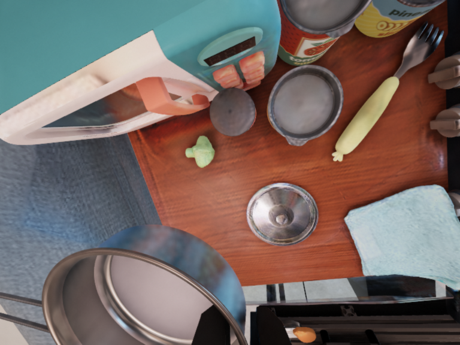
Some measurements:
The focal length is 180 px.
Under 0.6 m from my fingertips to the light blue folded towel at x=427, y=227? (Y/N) Y.
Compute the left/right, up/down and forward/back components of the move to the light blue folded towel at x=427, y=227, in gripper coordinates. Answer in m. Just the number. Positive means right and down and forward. (0.225, 0.026, 0.123)
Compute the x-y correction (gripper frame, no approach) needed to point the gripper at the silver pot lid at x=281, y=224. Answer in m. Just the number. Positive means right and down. (0.067, 0.044)
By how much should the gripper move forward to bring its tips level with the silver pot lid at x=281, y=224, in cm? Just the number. 16.1
